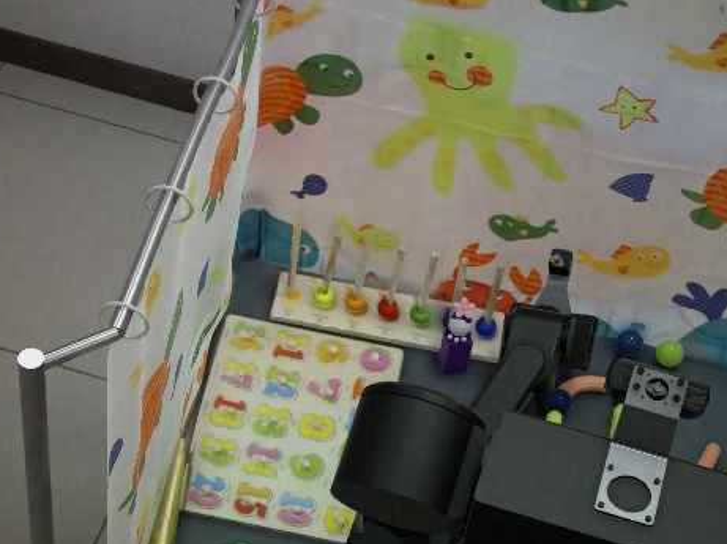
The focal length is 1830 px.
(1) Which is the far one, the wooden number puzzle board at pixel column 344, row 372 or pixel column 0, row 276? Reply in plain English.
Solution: It's pixel column 0, row 276.
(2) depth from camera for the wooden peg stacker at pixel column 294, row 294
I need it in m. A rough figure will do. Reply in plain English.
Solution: Maybe 2.4 metres.
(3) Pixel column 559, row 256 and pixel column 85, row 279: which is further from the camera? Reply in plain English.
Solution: Pixel column 85, row 279 is the more distant one.
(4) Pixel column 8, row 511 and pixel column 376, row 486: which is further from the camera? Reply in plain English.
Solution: Looks like pixel column 8, row 511.
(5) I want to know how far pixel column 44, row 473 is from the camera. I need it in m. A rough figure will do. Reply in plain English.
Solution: The camera is 1.6 metres from pixel column 44, row 473.
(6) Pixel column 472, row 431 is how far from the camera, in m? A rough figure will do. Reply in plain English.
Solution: It's about 1.7 metres away.
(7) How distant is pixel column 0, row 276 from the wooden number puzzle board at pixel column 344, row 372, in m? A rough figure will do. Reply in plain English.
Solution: The distance is about 1.2 metres.
